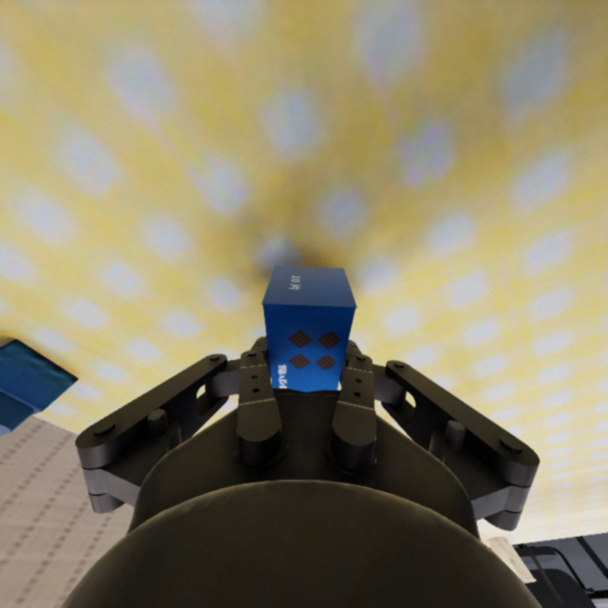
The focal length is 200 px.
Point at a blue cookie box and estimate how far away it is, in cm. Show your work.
Location: (292, 295)
Edges: (266, 327), (350, 331)
Span in the image = sqrt((350 - 266)**2 + (331 - 327)**2) = 84 px
Real span ~ 4.4 cm
Distance = focal length * real span / span in the image = 200 * 4.4 / 84 = 10.5 cm
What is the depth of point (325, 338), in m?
0.109
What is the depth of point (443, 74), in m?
0.105
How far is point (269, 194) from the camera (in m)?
0.132
